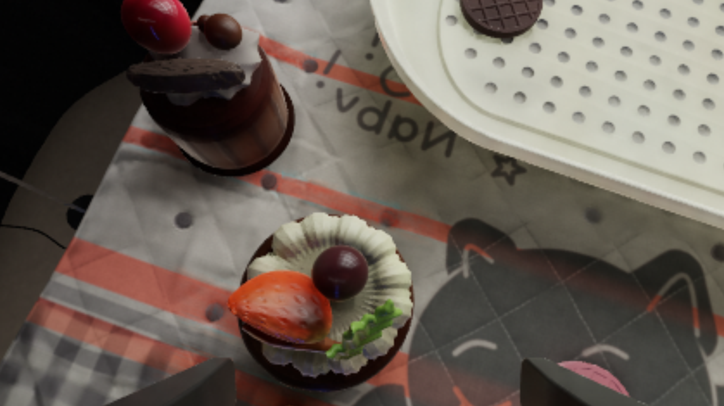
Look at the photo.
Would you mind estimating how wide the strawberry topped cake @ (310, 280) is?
About 6.1 cm.
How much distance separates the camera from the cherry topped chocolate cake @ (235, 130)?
About 16.8 cm.
